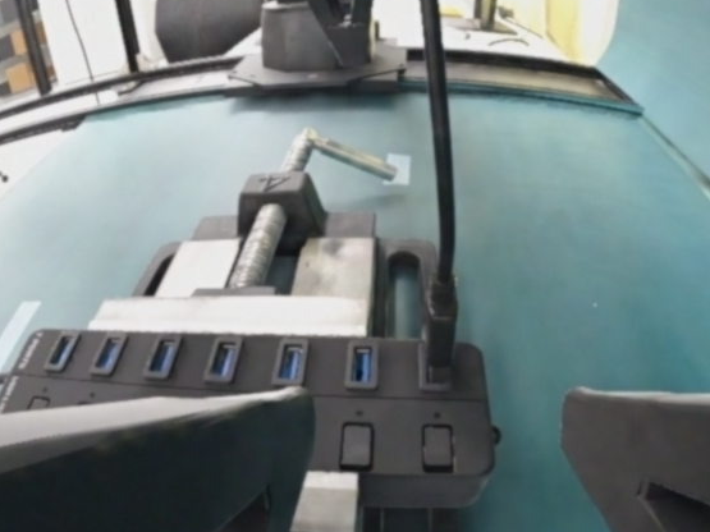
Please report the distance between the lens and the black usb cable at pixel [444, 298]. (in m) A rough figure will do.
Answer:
0.11 m
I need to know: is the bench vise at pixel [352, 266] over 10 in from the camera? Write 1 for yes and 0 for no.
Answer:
0
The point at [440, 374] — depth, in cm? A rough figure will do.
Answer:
12 cm
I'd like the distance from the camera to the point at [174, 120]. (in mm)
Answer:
473 mm
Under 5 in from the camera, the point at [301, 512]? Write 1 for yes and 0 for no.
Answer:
1
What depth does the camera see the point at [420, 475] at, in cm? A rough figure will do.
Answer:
10 cm
